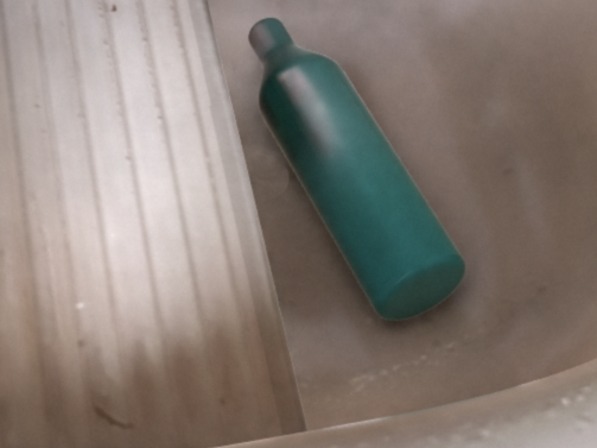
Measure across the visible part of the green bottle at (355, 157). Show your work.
Real size ~ 6.2 cm
Edges: (304, 190), (386, 138)
Apparent size = sqrt((386 - 304)**2 + (190 - 138)**2) = 97 px
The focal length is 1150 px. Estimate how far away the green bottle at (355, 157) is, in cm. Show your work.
Distance = focal length * real size / apparent size = 1150 * 6.2 / 97 = 73.5 cm
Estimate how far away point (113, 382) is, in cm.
49.7
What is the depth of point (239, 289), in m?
0.546
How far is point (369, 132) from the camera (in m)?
0.737
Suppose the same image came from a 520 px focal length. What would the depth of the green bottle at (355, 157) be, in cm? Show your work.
Distance = focal length * real size / apparent size = 520 * 6.2 / 97 = 33.2 cm
